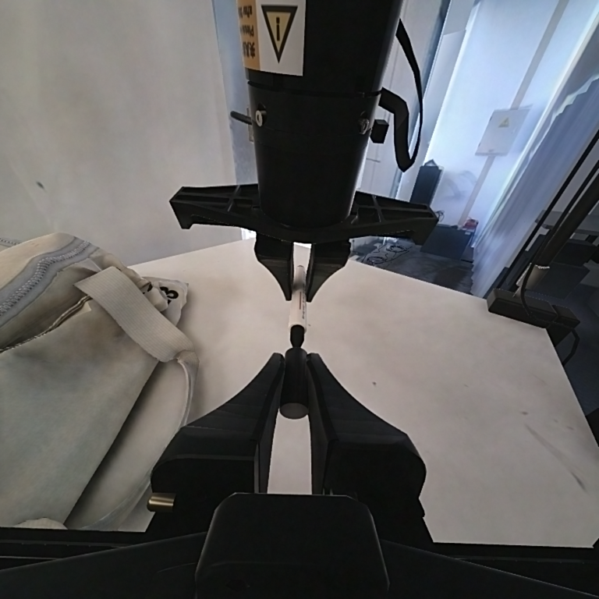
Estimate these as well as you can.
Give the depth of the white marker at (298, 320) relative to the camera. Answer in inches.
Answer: It's 5.6 inches away.
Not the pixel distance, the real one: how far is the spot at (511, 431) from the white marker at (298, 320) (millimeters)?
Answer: Roughly 243 millimeters in a straight line.
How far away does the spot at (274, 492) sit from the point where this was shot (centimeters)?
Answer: Looks like 15.0 centimeters.
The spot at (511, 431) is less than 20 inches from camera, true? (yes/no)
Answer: Yes
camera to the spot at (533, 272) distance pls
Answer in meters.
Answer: Close to 0.332 meters.
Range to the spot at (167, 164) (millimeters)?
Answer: Estimated at 475 millimeters.
